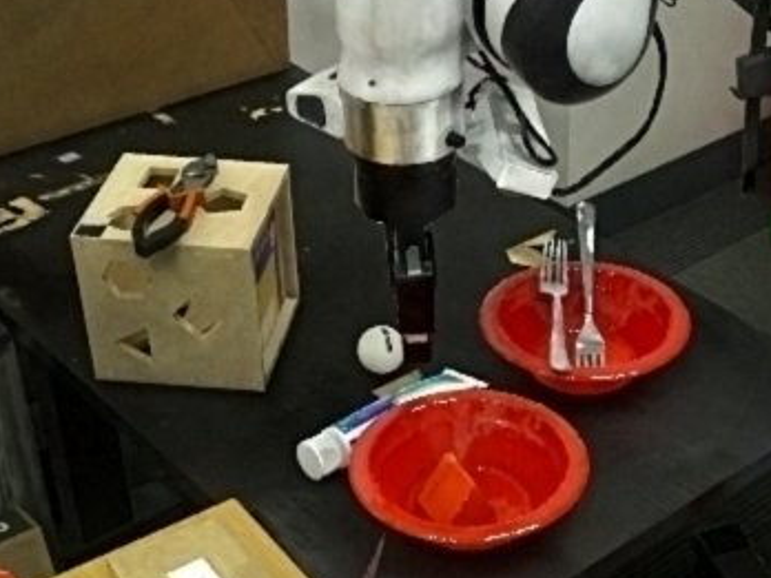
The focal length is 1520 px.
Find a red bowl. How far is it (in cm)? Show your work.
Position in the image: (512, 470)
Endpoints: (348, 470), (588, 470)
Span in the image = 588 - 348 = 240 px
True span ≈ 17.6 cm
Distance = focal length × true span / span in the image = 1520 × 17.6 / 240 = 111.5 cm
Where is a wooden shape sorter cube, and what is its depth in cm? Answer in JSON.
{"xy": [255, 211], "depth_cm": 122.9}
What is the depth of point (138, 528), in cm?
219.1
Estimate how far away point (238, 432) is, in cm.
122.2
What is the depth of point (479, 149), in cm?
107.3
